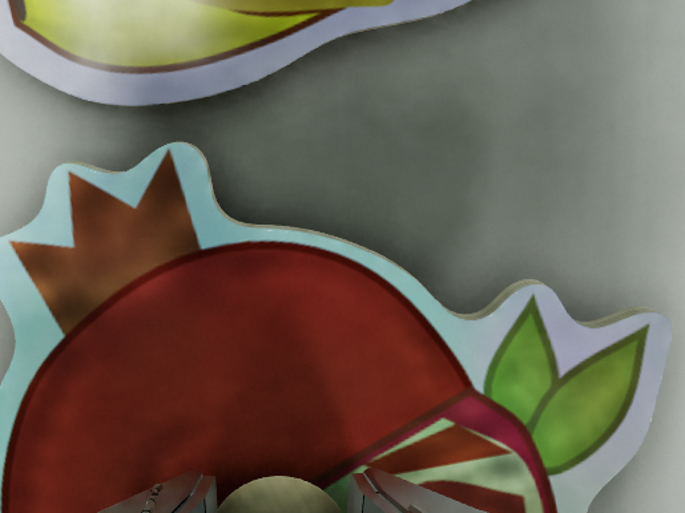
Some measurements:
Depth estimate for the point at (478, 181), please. 14.5 cm
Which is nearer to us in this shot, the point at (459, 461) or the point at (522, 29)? The point at (459, 461)
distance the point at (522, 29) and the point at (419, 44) 1.2 cm
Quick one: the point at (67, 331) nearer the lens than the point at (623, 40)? Yes
